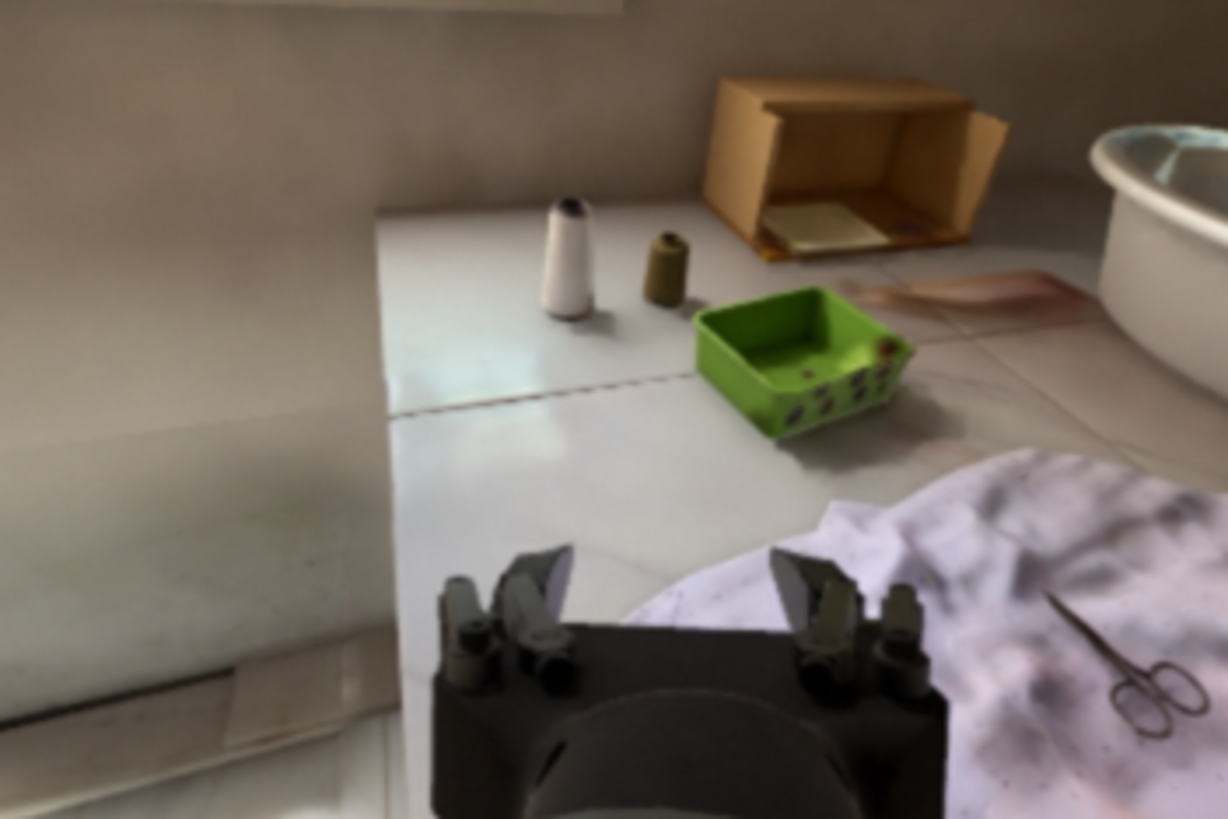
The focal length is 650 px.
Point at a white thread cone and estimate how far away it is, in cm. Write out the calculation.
Pixel: (565, 257)
Edge pixels: (568, 199), (568, 322)
Size in pixels = 322 − 199 = 123 px
True size ≈ 11.2 cm
Depth = focal length × true size / size in pixels = 650 × 11.2 / 123 = 59.2 cm
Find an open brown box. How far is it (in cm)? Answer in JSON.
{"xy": [851, 127], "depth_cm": 90.4}
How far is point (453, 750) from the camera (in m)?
0.112
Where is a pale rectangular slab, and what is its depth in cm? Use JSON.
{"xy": [844, 229], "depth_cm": 82.9}
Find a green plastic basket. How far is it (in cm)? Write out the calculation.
Pixel: (855, 376)
Edge pixels: (710, 382), (897, 336)
Size in pixels = √((897 − 710)² + (382 − 336)²) = 193 px
True size ≈ 16.4 cm
Depth = focal length × true size / size in pixels = 650 × 16.4 / 193 = 55.2 cm
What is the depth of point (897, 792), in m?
0.103
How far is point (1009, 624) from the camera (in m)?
0.354
